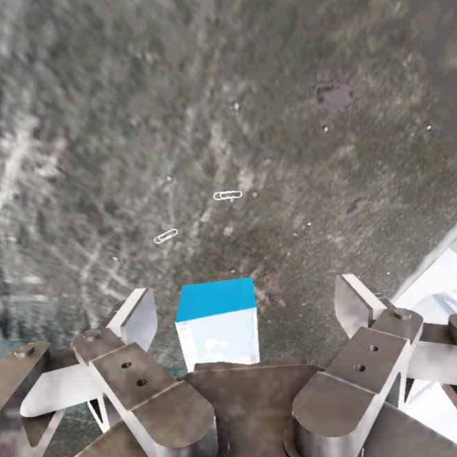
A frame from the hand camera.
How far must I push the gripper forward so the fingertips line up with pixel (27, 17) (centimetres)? Approx. 12.8 centimetres
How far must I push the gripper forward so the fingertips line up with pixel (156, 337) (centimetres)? Approx. 21.3 centimetres
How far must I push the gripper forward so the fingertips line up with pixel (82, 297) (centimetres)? Approx. 19.4 centimetres
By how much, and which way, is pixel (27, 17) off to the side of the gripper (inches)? 6.1 inches left
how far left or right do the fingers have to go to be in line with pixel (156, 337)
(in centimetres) 10.6 centimetres left
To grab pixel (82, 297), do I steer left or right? Left
